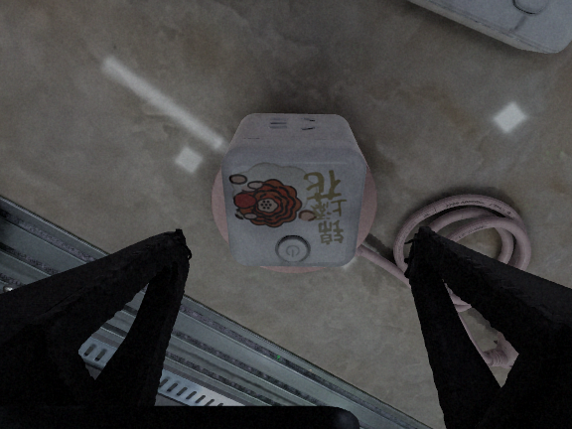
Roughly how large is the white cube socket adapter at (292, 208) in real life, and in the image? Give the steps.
True size ~ 7.3 cm
Endpoints: (292, 266), (294, 114)
Size in pixels = sqrt((294 - 292)**2 + (266 - 114)**2) = 152 px
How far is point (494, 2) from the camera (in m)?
0.152
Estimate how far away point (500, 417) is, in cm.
7.0
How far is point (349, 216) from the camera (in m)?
0.142
